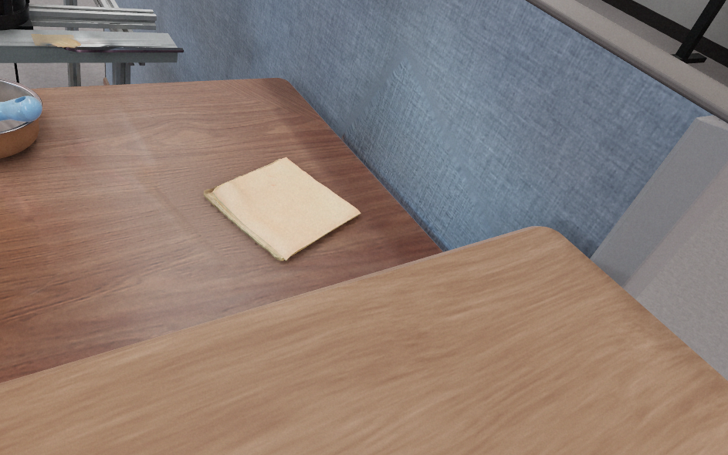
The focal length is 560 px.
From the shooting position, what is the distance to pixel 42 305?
1.224ft

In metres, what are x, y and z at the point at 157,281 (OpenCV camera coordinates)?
(-0.153, 0.040, 0.413)

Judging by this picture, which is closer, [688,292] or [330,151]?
[330,151]

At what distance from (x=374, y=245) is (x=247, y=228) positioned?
0.376 feet

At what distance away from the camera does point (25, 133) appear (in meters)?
0.471

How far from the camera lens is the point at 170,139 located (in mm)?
549

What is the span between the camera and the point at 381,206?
555mm

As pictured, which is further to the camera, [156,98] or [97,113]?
[156,98]

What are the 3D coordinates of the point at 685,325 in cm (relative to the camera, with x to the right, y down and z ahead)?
(89.9, 27.5, 157.5)

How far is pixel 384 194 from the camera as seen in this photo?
0.571m

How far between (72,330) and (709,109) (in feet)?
1.364

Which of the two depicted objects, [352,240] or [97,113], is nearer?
[352,240]

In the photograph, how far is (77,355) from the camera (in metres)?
0.352

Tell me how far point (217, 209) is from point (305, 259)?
0.092m

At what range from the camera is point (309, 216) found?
0.505 m

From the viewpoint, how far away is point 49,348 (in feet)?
1.151

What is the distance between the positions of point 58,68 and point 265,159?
152.8 centimetres
